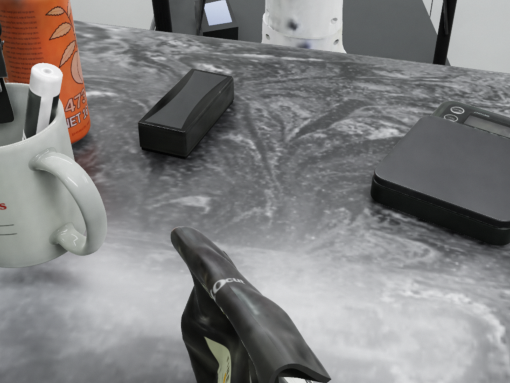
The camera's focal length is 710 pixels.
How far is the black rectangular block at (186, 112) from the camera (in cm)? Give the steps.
Real size ~ 5.4 cm
Opposite edges: (165, 94), (208, 131)
Apparent size = sqrt((208 - 165)**2 + (131 - 94)**2) = 57 px
Depth = focal length * real size / apparent size = 710 * 5.4 / 57 = 67.3 cm
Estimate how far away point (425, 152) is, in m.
0.636
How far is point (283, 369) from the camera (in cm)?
28.5
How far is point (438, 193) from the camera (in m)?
0.587
